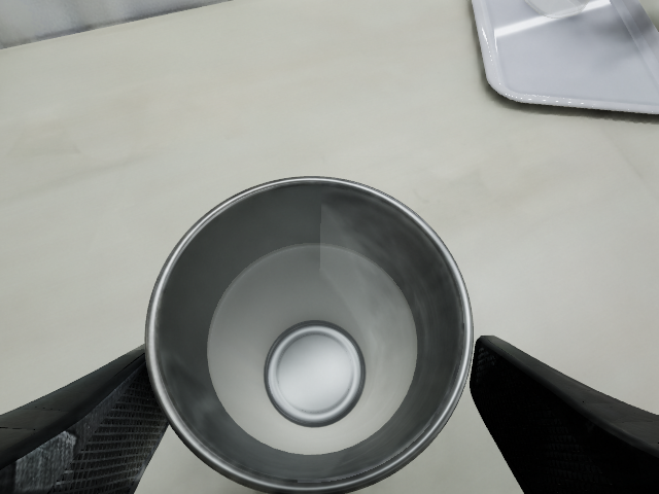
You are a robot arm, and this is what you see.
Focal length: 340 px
pixel (144, 251) horizontal side vs hand = left
the metal cup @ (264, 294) L/R of the jaws = left
lateral correction for pixel (10, 263) = left
